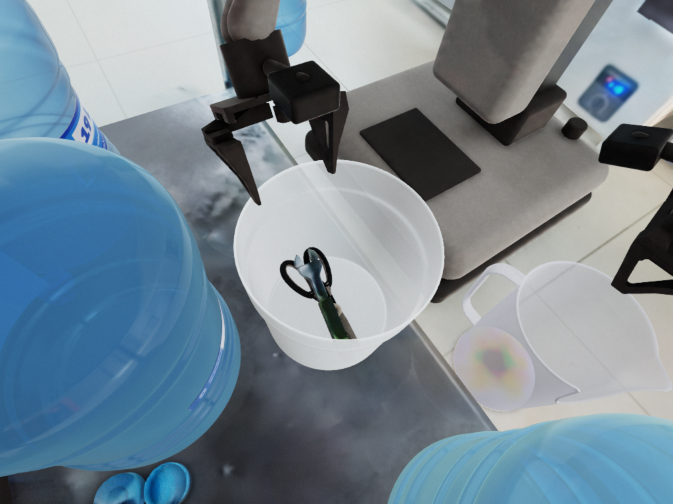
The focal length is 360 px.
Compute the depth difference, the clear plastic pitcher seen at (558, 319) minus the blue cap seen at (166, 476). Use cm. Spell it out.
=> Thirteen centimetres
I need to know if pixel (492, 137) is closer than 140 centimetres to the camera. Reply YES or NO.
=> YES
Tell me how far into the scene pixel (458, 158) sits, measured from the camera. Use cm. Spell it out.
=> Seventy centimetres
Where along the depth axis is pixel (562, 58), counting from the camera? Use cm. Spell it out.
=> Sixty-three centimetres
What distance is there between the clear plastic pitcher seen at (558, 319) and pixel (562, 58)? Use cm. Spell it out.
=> Forty-five centimetres
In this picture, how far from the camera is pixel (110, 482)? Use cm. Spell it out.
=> Forty-seven centimetres
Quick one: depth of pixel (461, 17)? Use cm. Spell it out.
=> Fifty-six centimetres
